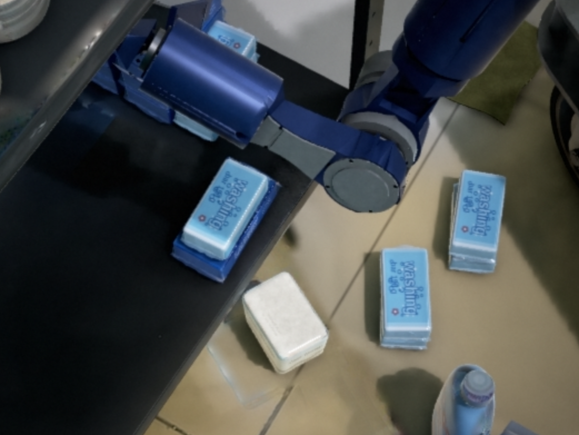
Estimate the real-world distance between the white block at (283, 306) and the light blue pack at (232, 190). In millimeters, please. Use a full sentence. The distance separating the white block at (283, 306) and the light blue pack at (232, 190) is roughly 132 millimeters.
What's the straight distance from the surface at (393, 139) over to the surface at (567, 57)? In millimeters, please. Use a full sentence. As the crow flies, the surface at (393, 139) to the surface at (567, 57) is 328 millimeters.
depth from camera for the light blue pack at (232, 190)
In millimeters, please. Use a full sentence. The range from the camera to the light blue pack at (232, 190) is 1189 millimeters.
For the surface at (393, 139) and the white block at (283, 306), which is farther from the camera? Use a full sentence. Depth comparison of the surface at (393, 139) and the white block at (283, 306): the farther is the white block at (283, 306).
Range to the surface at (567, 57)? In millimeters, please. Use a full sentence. From the lens, the surface at (567, 57) is about 1095 millimeters away.
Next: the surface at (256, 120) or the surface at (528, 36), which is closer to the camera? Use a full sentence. Between the surface at (256, 120) and the surface at (528, 36), the one more in the foreground is the surface at (256, 120).
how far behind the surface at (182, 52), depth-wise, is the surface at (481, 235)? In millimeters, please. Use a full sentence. The camera's distance to the surface at (481, 235) is greater than its distance to the surface at (182, 52) by 451 millimeters.
